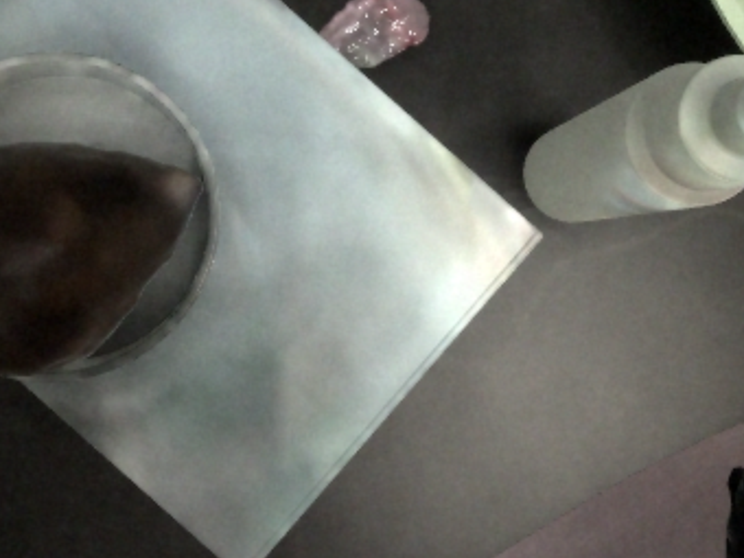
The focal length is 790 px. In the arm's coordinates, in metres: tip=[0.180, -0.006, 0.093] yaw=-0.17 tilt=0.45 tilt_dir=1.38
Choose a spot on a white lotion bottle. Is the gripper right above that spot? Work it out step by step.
White lotion bottle: pixel (716, 145)
Where the gripper would land: (327, 403)
Offset right in the picture ≈ 0.086 m
Offset up in the picture ≈ 0.054 m
Picture right, in the arm's axes = (cos(yaw), sin(yaw)) = (cos(-0.17), sin(-0.17)) = (0.986, -0.169)
Picture up, in the arm's axes = (-sin(yaw), cos(yaw)) = (0.169, 0.986)
Move = offset right · picture right + offset up · picture up = 0.086 · (0.986, -0.169) + 0.054 · (0.169, 0.986) = (0.094, 0.039) m
Target = tip + move = (0.180, -0.006) + (0.094, 0.039) = (0.274, 0.033) m
Length of the move = √(0.094² + 0.039²) = 0.102 m
Lined up (within 0.02 m)? 0.102 ≥ 0.02, so no
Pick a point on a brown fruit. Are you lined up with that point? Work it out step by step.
Brown fruit: pixel (84, 248)
Where the gripper would land: (327, 403)
Offset right in the picture ≈ -0.040 m
Offset up in the picture ≈ 0.034 m
Picture right, in the arm's axes = (cos(yaw), sin(yaw)) = (cos(-0.17), sin(-0.17)) = (0.986, -0.169)
Picture up, in the arm's axes = (-sin(yaw), cos(yaw)) = (0.169, 0.986)
Move = offset right · picture right + offset up · picture up = -0.040 · (0.986, -0.169) + 0.034 · (0.169, 0.986) = (-0.034, 0.040) m
Target = tip + move = (0.180, -0.006) + (-0.034, 0.040) = (0.146, 0.034) m
Length of the move = √((-0.034)² + 0.040²) = 0.052 m
Lined up (within 0.02 m)? 0.052 ≥ 0.02, so no
